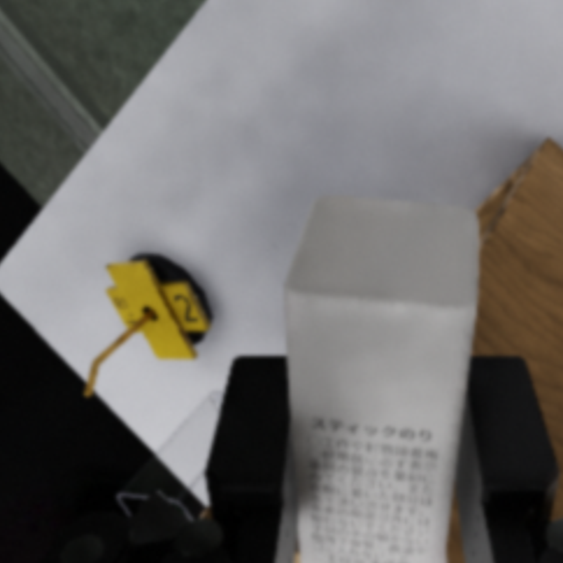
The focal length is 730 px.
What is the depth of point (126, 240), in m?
0.484
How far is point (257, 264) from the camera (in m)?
0.440
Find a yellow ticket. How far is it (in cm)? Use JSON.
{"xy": [173, 345], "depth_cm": 48.9}
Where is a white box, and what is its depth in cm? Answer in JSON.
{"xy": [394, 287], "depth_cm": 7.0}
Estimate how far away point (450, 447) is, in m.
0.079
